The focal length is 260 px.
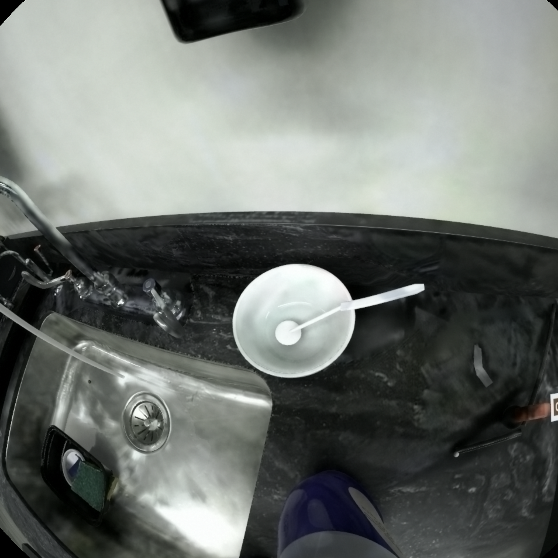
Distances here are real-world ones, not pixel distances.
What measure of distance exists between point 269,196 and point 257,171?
2.9 centimetres

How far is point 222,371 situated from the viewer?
32.4 cm

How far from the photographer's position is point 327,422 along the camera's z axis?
231 mm

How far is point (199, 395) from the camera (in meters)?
0.411

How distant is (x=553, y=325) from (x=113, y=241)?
0.639m

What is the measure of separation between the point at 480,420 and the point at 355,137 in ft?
0.981

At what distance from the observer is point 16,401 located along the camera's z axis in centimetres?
30.6

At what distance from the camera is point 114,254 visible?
1.212 ft

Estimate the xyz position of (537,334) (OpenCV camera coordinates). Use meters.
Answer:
(0.331, 0.073, 0.213)

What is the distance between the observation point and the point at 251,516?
0.186 meters

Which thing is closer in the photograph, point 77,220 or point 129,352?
point 77,220

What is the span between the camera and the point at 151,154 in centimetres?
21.0

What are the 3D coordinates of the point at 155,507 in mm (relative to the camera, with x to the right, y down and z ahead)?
(-221, 404, 303)

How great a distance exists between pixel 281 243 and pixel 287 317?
86mm

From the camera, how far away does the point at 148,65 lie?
133 millimetres

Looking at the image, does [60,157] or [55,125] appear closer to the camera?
[55,125]
